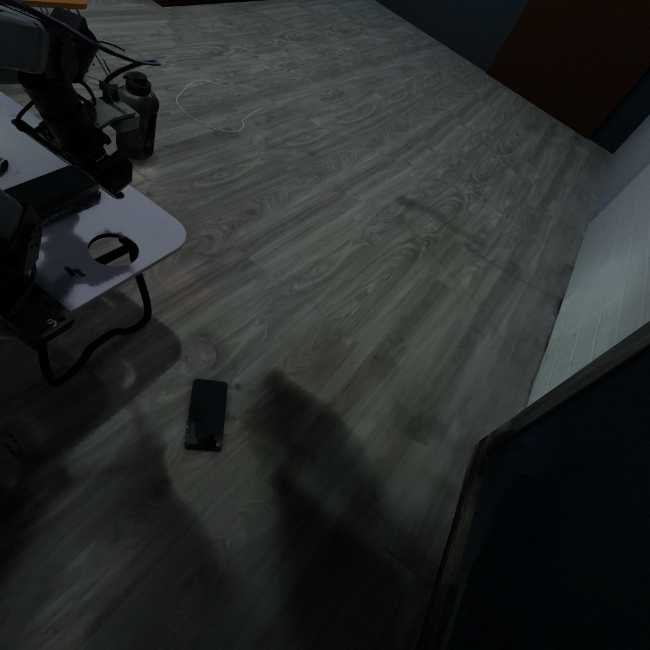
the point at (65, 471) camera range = 31.6 inches
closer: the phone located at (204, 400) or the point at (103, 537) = the point at (103, 537)
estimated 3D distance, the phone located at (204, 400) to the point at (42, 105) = 23.1 inches
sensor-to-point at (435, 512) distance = 39.7 inches
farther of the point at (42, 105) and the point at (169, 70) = the point at (169, 70)
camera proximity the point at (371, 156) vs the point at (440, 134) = the point at (371, 156)
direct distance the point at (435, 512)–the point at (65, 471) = 29.3 inches
